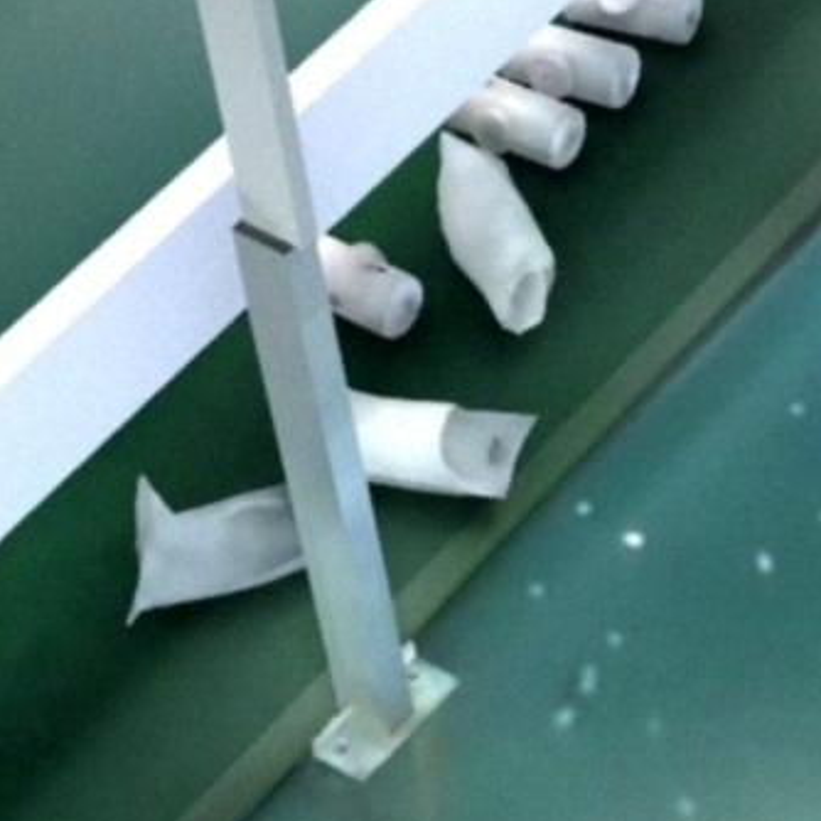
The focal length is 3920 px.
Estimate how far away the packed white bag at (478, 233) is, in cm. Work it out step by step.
True size ≈ 6.1 cm
Opposite edges: (449, 250), (528, 207)
Apparent size = √((528 - 449)² + (250 - 207)²) = 90 px
Depth = focal length · true size / apparent size = 3920 · 6.1 / 90 = 265.7 cm
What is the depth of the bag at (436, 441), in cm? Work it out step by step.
True size ≈ 5.8 cm
Opposite edges: (429, 491), (442, 403)
Apparent size = √((442 - 429)² + (491 - 403)²) = 89 px
Depth = focal length · true size / apparent size = 3920 · 5.8 / 89 = 255.5 cm
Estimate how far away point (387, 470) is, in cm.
254.0
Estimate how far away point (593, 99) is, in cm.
278.1
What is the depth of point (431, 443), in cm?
253.0
